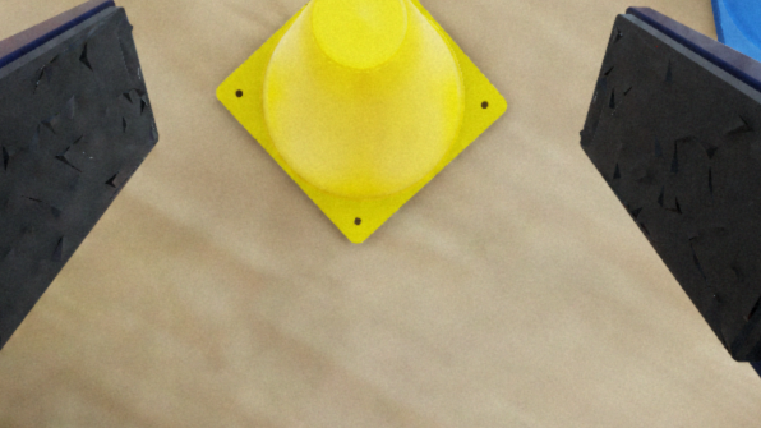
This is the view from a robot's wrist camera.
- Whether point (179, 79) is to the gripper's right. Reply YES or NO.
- NO
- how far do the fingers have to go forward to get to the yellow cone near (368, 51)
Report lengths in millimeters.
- Approx. 39 mm.
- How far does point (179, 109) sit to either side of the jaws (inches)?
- I'd say 4.7 in left.
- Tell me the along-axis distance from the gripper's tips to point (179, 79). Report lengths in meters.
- 0.197 m forward.
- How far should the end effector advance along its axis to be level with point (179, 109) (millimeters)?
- 188 mm in the pointing direction.
